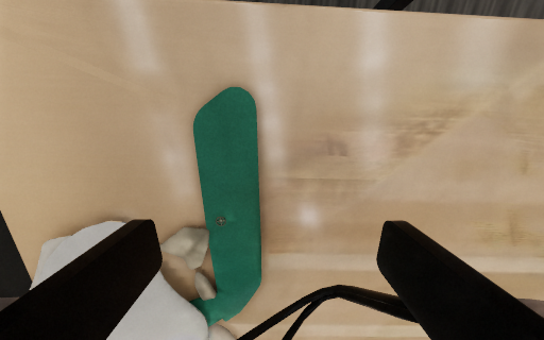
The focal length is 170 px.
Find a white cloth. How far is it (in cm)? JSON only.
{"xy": [194, 241], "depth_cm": 20.1}
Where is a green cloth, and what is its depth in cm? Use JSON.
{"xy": [228, 128], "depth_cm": 17.0}
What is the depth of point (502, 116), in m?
0.18
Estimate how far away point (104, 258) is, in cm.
4.4
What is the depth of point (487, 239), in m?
0.22
